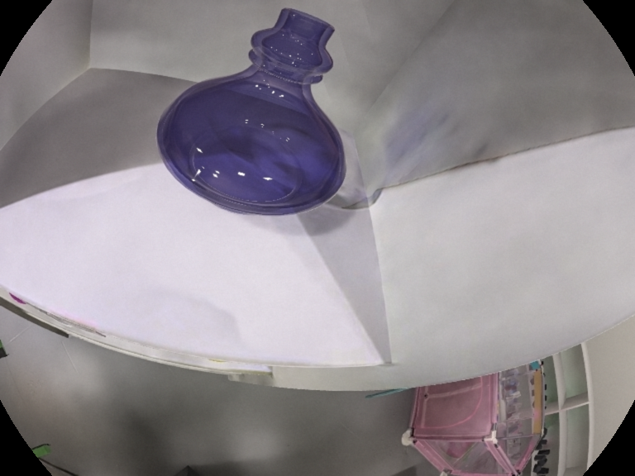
Estimate, in the real 3D scene, the distance from the purple-blue bottle at (x=233, y=121) to the spot at (x=183, y=469). Use cm.
The spot at (x=183, y=469) lies at a distance from the purple-blue bottle at (x=233, y=121) of about 123.3 centimetres.
I want to know how far the spot at (x=387, y=392) is from the camera. Use cm.
Seen from the camera, the spot at (x=387, y=392) lies at a depth of 71.1 centimetres.
Between the purple-blue bottle at (x=233, y=121) and the spot at (x=183, y=469), what's closest to the camera?
Comparing the purple-blue bottle at (x=233, y=121) with the spot at (x=183, y=469), the nearer to the camera is the purple-blue bottle at (x=233, y=121).
